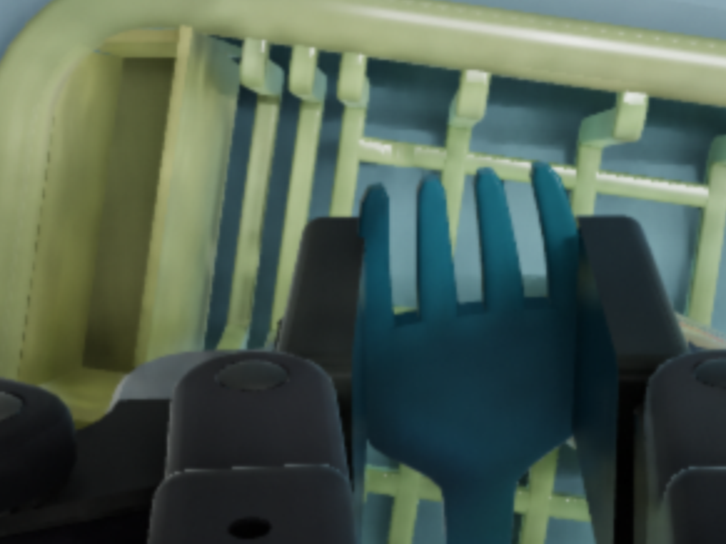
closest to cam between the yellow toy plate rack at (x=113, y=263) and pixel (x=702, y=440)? Pixel (x=702, y=440).
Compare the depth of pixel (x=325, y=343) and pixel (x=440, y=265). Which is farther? Pixel (x=440, y=265).
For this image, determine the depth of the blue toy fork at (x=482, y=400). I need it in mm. 175 millimeters.
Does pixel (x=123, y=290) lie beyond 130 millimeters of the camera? Yes.
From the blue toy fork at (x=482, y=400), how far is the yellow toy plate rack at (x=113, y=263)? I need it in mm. 160 millimeters.
